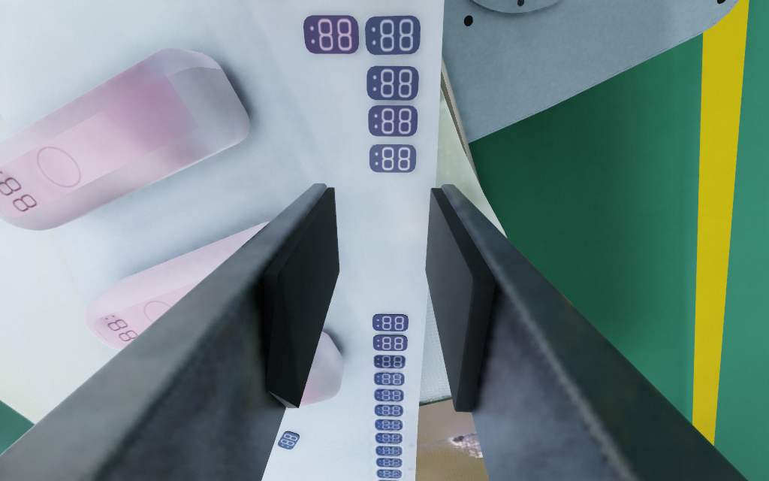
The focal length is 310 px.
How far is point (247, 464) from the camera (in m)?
0.041
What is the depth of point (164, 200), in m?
0.129
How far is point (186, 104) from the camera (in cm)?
9.0
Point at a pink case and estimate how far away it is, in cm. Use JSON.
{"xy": [44, 178], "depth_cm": 10.0}
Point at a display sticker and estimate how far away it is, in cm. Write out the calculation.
Position in the image: (396, 29)
Opposite edges: (365, 36), (420, 34)
Apparent span = sqrt((420 - 365)**2 + (36 - 34)**2) = 55 px
Physical span ~ 1.8 cm
Distance = focal length * physical span / apparent span = 310 * 1.8 / 55 = 10.1 cm
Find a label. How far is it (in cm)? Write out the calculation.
Position in the image: (379, 86)
Opposite edges: (366, 82), (418, 83)
Apparent span = sqrt((418 - 366)**2 + (83 - 82)**2) = 52 px
Physical span ~ 1.8 cm
Distance = focal length * physical span / apparent span = 310 * 1.8 / 52 = 10.7 cm
